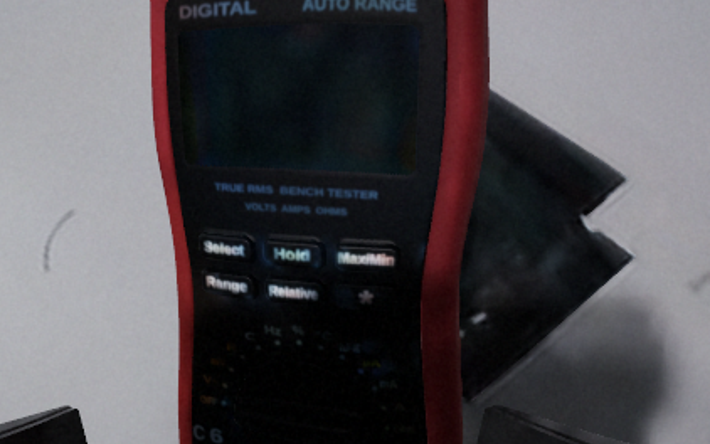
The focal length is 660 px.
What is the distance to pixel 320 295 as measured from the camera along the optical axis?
15.8 centimetres

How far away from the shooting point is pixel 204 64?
151 millimetres

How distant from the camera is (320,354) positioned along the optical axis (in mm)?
166

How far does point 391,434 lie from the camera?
0.555 ft

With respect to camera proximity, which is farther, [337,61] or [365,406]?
[365,406]

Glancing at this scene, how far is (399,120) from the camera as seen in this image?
14.6 cm

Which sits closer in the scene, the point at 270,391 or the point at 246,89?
the point at 246,89

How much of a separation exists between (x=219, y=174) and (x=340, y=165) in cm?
3.0

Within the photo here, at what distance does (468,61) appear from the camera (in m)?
0.139

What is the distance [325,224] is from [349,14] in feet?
0.156

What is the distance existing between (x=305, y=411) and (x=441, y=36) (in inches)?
3.81

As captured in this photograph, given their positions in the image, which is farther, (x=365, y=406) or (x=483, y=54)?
(x=365, y=406)

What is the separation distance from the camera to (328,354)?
0.165 meters

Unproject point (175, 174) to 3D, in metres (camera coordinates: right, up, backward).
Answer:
(-0.045, 0.012, -0.160)

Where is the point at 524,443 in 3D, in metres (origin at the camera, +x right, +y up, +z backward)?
(0.026, -0.034, -0.105)

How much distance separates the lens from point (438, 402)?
0.162 m

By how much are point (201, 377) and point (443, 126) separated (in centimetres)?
9.3
